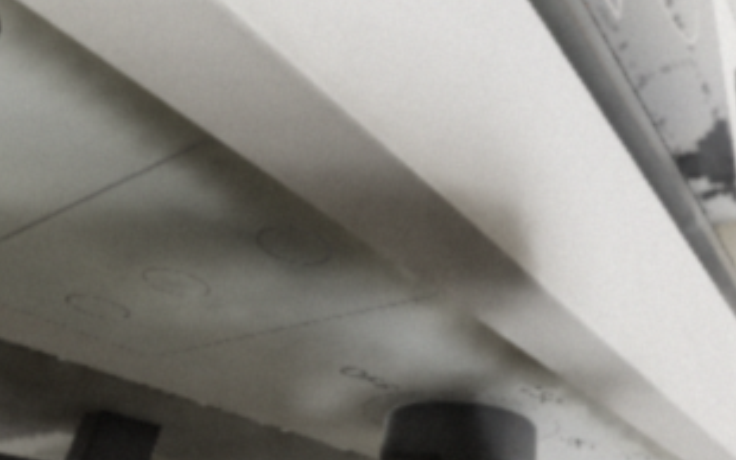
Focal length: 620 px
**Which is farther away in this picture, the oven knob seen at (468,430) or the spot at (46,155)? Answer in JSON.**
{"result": "oven knob seen at (468,430)"}

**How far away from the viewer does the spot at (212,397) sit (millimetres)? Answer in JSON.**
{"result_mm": 171}

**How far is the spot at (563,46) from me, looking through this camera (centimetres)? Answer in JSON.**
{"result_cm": 9.0}

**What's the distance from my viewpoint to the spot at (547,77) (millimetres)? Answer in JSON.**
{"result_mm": 84}

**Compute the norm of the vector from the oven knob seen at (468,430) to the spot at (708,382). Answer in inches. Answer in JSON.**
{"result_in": 2.1}

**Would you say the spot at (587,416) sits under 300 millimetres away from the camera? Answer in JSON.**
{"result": true}

